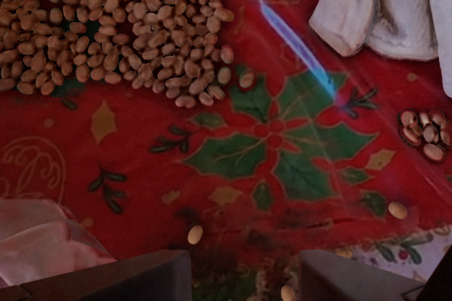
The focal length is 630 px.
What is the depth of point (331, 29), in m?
0.318
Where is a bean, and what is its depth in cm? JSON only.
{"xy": [430, 150], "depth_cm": 30.6}
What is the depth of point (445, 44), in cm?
30.3
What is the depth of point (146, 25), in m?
0.324
